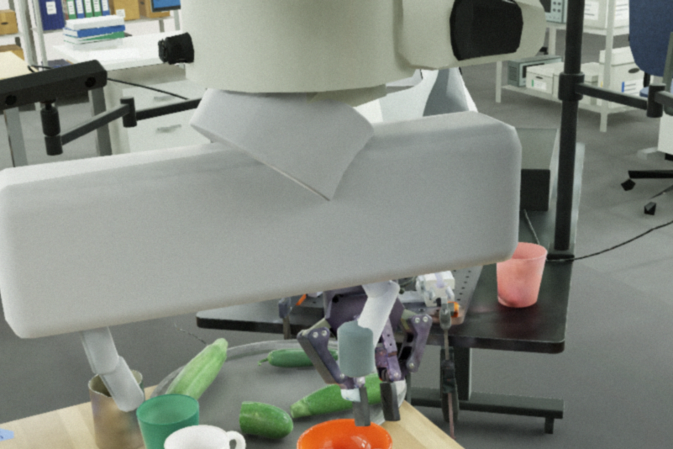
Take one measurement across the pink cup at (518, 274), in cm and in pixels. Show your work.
Physical size ≈ 11.0 cm
Opposite edges: (511, 306), (525, 243)
Size in pixels = √((525 - 511)² + (306 - 243)²) = 65 px
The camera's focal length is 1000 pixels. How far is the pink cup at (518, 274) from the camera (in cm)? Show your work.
Depth = focal length × physical size / size in pixels = 1000 × 11.0 / 65 = 169.2 cm
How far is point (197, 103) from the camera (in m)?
1.75
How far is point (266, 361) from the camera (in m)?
1.48
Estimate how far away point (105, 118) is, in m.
1.59
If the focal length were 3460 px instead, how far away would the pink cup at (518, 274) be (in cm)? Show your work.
Depth = focal length × physical size / size in pixels = 3460 × 11.0 / 65 = 585.5 cm
